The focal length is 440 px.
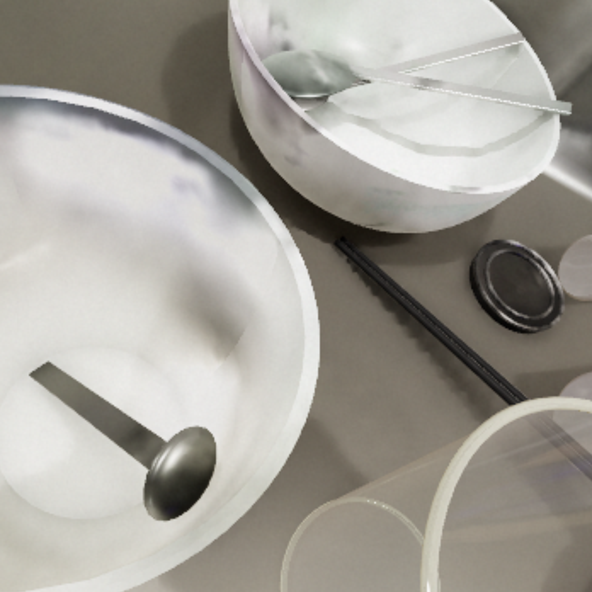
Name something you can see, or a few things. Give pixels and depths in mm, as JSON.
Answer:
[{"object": "chopstick", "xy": [434, 330], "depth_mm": 224}, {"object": "black disc", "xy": [509, 293], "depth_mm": 272}, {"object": "tall glass", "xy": [514, 555], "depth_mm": 140}, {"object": "spoon", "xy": [186, 475], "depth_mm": 102}]

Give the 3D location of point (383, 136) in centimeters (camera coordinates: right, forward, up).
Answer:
(5.2, 31.2, 8.8)

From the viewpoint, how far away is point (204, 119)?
0.274 metres

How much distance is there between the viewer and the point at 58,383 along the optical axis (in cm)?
15.1

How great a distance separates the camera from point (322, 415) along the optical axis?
197 mm

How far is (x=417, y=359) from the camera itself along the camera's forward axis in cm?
23.2

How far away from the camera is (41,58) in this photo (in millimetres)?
258

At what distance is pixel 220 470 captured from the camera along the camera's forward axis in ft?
0.435

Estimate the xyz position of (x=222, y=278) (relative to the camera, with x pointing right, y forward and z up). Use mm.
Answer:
(-24, 142, 1)

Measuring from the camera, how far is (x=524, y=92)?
0.290 metres

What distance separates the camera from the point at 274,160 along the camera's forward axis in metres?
0.230

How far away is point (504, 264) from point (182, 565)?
0.244 meters

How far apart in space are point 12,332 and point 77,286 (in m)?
0.028
